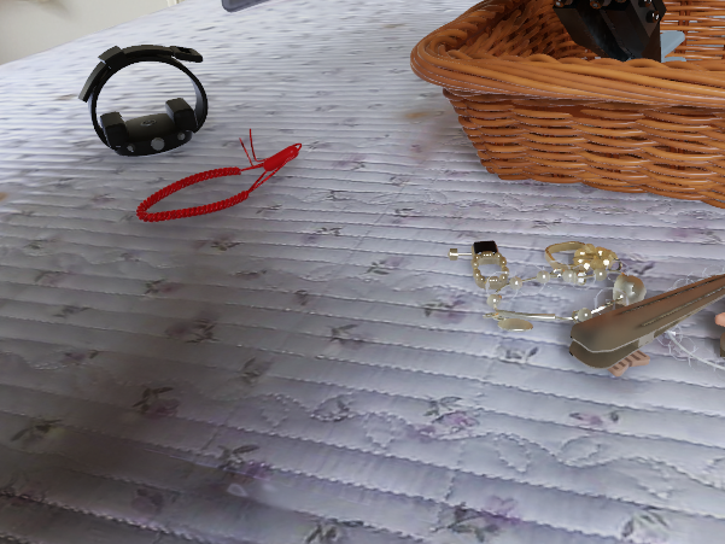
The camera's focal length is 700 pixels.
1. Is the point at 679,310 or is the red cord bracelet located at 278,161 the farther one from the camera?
The red cord bracelet located at 278,161.
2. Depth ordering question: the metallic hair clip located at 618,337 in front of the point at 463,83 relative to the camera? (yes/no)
Yes.
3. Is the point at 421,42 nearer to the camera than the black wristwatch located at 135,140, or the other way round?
The point at 421,42.
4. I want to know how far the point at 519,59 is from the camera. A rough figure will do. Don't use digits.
Twenty-seven centimetres.
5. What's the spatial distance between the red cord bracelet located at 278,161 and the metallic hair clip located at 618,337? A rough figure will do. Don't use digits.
Twenty centimetres.
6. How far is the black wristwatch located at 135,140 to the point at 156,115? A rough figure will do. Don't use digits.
Four centimetres.
